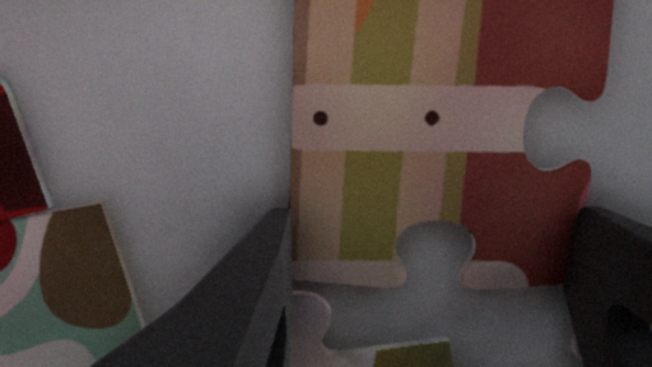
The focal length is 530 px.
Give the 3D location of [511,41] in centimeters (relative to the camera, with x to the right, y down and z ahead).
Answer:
(2.7, -2.1, 7.8)

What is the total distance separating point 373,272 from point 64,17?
0.200ft

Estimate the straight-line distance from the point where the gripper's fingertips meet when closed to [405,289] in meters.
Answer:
0.01

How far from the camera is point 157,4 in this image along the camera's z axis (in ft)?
0.26

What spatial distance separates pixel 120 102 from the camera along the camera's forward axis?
8.2cm

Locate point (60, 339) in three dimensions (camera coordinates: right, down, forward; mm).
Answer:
(-44, 26, 88)

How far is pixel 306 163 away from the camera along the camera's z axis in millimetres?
82

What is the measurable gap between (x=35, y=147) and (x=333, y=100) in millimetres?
47

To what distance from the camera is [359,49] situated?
7.8 centimetres

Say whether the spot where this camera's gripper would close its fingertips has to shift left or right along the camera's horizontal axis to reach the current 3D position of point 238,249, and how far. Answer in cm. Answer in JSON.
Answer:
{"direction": "left", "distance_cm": 2.7}

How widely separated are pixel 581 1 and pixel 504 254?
0.04 meters

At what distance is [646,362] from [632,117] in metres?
0.04

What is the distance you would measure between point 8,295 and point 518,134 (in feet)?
0.28

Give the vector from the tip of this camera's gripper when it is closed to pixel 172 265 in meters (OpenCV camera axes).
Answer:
(-0.042, 0.005, 0.003)

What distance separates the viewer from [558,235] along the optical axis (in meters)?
0.08

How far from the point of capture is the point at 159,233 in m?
0.09

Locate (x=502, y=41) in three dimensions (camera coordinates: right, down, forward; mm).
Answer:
(26, -21, 78)

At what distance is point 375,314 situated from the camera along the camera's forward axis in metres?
0.09

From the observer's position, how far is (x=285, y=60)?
8.1 cm

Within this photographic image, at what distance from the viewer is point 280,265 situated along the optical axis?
6.4 cm

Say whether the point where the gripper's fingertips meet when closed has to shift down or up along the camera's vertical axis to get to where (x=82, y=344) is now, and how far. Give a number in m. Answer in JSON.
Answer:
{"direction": "down", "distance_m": 0.018}
